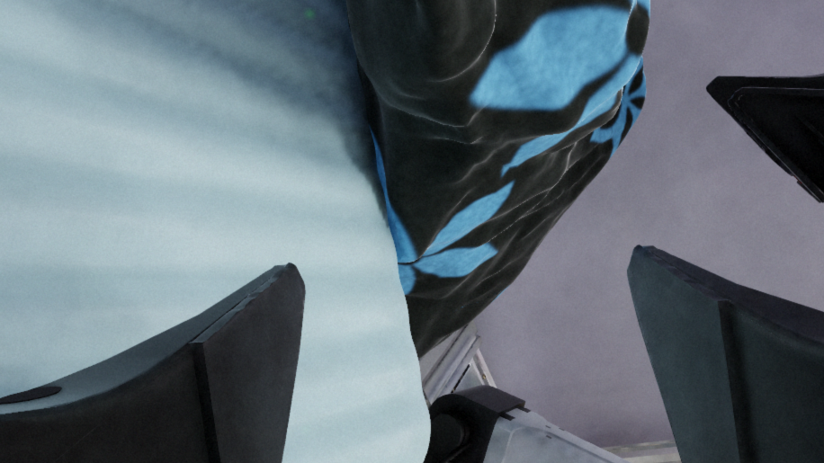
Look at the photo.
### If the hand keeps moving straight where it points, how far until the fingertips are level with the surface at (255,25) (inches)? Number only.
5.7

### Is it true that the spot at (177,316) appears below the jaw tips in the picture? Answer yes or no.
Yes.

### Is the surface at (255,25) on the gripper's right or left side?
left

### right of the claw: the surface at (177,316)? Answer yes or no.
No.

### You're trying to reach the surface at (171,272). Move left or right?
left

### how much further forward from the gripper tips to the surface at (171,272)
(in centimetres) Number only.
2.3

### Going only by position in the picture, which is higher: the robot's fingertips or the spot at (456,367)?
The robot's fingertips.

